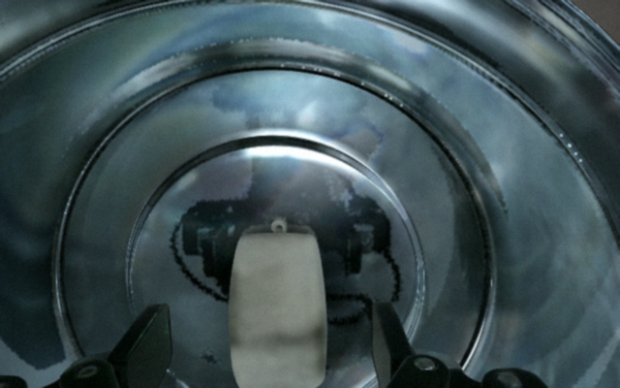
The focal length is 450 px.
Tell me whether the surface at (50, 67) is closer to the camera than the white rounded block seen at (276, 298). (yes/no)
yes
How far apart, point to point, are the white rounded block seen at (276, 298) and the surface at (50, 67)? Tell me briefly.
Looks like 99 mm.
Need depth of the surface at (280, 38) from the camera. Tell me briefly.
139 mm.
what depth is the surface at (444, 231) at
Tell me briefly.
Estimated at 193 mm.
